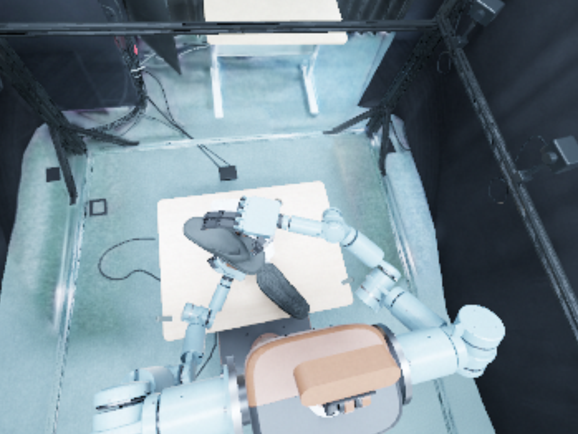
i need the depth for the black flip flop at x=285, y=302
Measure in m. Answer in JSON.
Answer:
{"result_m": 1.41}
What depth does the camera see the point at x=545, y=260 at in m? Answer in JSON.
Answer:
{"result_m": 1.24}
Range to the point at x=25, y=169 in m? Answer in JSON.
Answer:
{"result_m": 2.03}
Depth of the point at x=441, y=143 from the viewer in m? Answer in JSON.
Answer:
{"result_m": 2.17}
What's the camera's distance to the point at x=431, y=429 in m? Answer in JSON.
Answer:
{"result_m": 1.96}
ok so the point at x=191, y=249 and the point at x=14, y=340, which one is further away from the camera in this shot
Answer in JSON.
Answer:
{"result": "point at x=14, y=340"}
What's the range from the camera to the point at x=575, y=191 in m? Answer in JSON.
Answer:
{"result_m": 1.36}
